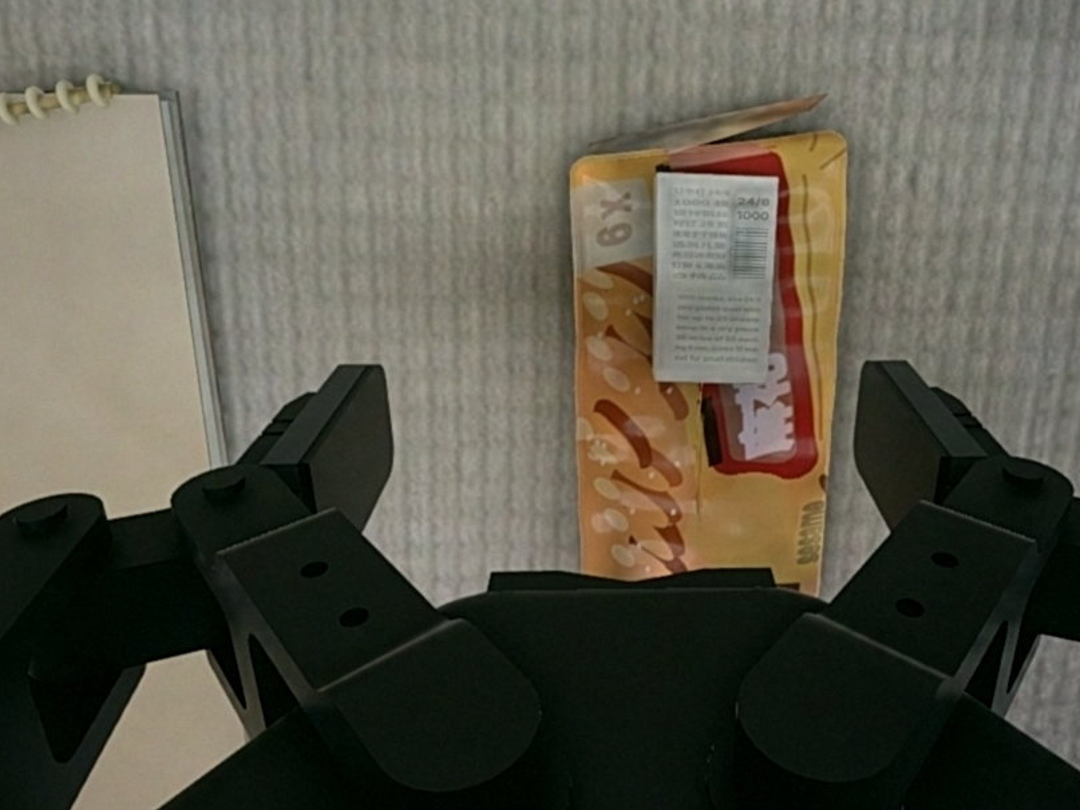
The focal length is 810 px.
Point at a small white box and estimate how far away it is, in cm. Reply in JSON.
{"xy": [695, 229], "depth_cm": 20.6}
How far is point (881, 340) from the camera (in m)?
0.253
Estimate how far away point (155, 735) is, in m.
0.259
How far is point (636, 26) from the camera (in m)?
0.229
